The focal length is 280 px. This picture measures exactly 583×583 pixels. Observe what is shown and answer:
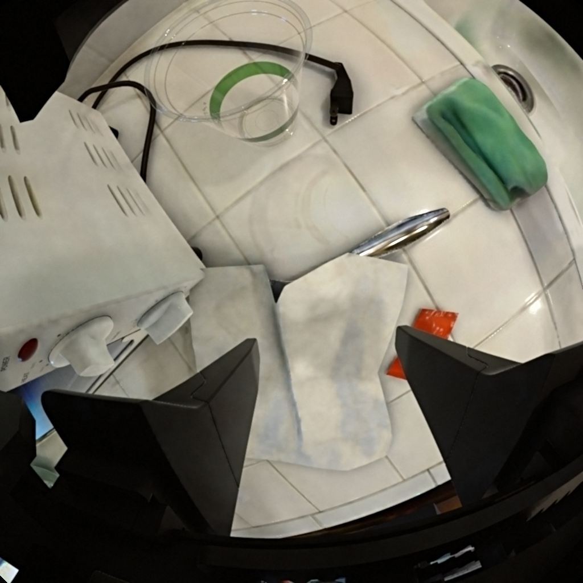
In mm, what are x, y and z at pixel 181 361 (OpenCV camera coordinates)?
(-109, 70, 258)

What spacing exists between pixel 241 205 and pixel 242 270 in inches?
2.23

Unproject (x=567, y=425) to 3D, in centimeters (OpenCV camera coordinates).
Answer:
(5.2, 2.5, 3.0)

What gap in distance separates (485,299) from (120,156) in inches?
13.40

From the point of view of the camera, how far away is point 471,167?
0.581ft

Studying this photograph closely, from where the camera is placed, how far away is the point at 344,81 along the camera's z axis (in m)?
0.176

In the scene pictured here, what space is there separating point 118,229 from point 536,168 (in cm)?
32.8

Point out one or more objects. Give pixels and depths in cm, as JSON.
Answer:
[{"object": "black power cord", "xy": [339, 104], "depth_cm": 18.5}, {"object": "clear plastic cup", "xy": [238, 41], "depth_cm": 13.4}, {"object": "metal utensil", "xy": [377, 245], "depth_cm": 20.2}, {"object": "green sponge", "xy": [481, 127], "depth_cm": 16.9}]

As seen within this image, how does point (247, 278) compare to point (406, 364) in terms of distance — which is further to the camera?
point (247, 278)

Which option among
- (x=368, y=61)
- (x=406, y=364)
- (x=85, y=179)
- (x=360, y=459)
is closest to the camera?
(x=406, y=364)

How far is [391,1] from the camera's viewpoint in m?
0.163

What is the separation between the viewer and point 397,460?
0.795 feet

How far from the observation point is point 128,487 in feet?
0.112

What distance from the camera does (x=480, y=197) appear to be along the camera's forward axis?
0.628 ft

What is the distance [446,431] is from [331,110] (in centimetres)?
21.4

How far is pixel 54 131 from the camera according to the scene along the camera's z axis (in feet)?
0.404

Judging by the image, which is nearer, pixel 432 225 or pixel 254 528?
pixel 432 225

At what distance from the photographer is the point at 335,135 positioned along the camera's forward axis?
0.202 meters
